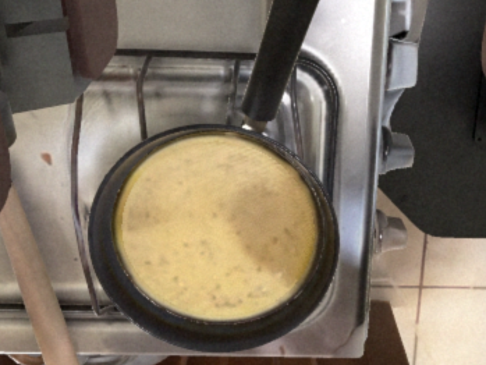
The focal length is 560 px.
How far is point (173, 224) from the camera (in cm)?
32.2
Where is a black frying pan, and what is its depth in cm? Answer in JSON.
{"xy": [272, 57], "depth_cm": 25.3}
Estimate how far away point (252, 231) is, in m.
0.32
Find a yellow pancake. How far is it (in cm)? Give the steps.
Location: (198, 236)
Opposite edges: (111, 227), (324, 227)
Span in pixels = 324 - 111 = 213 px
Real span ~ 12.2 cm
Distance from the camera = focal length * real span / span in pixels = 560 * 12.2 / 213 = 32.1 cm
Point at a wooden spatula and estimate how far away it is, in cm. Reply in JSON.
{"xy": [39, 289], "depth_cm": 36.6}
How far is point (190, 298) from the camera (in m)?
0.34
